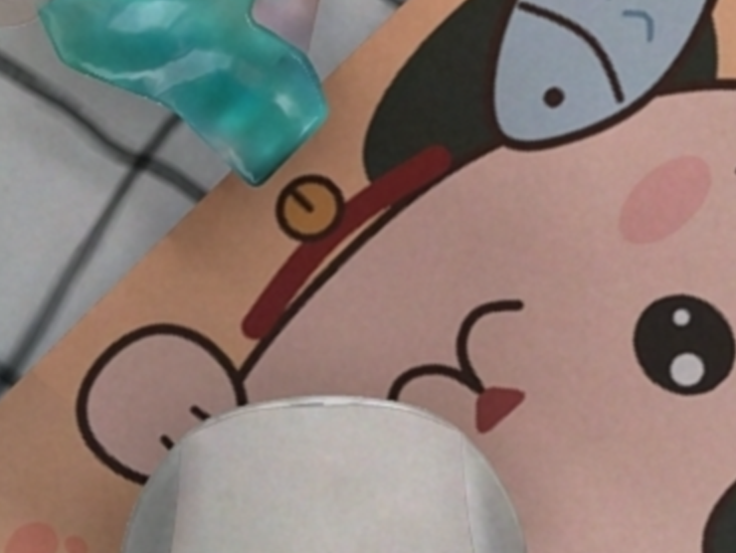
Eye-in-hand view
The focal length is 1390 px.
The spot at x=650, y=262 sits 0.24 metres from the camera.
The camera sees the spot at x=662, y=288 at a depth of 0.24 metres.
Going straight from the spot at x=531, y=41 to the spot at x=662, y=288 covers 0.05 metres.
